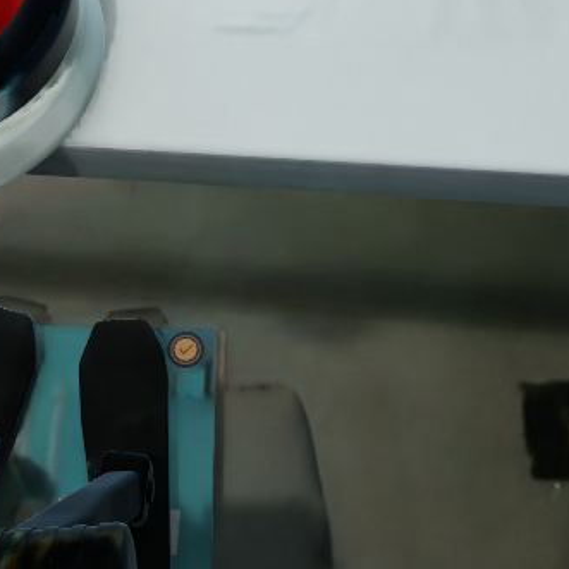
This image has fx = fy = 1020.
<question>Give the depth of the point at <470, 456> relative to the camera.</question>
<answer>41.7 in or so.</answer>
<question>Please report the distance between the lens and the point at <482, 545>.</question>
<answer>It's roughly 40.7 in from the lens.</answer>
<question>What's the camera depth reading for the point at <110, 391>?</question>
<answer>I'd say 39.1 in.</answer>
